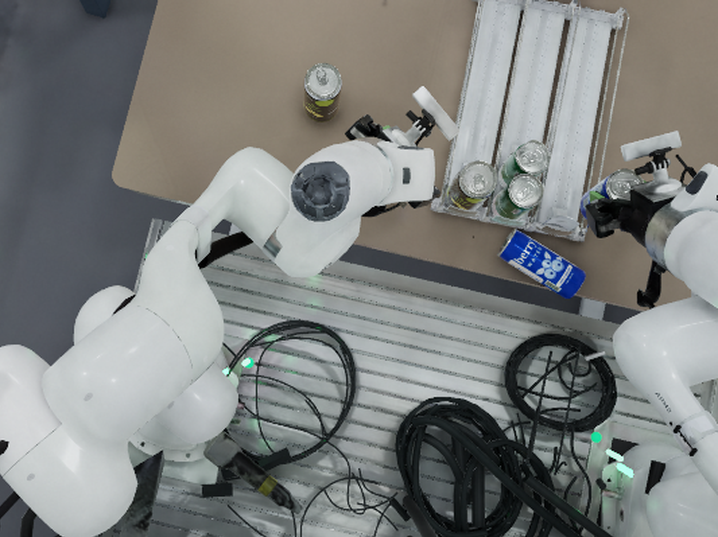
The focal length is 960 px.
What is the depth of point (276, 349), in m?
1.668
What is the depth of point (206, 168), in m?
1.566
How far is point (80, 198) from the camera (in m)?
2.488
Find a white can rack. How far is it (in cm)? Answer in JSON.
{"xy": [473, 140], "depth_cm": 155.5}
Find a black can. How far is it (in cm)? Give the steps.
Position in the image: (476, 185)
Edge pixels: (458, 173), (485, 200)
Span in pixels = √((485 - 458)² + (200 - 173)²) = 38 px
Real span ≈ 5.7 cm
Depth = focal length × real span / span in pixels = 960 × 5.7 / 38 = 144.0 cm
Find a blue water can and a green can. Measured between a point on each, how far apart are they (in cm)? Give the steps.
Blue water can: at (557, 272), depth ≈ 148.3 cm
Green can: at (526, 194), depth ≈ 141.2 cm
Offset across the image ≈ 13.3 cm
Depth offset = 148.3 - 141.2 = 7.1 cm
Straight-line distance = √(offset across the image² + depth offset²) = √(13.3² + 7.1²) = 15.1 cm
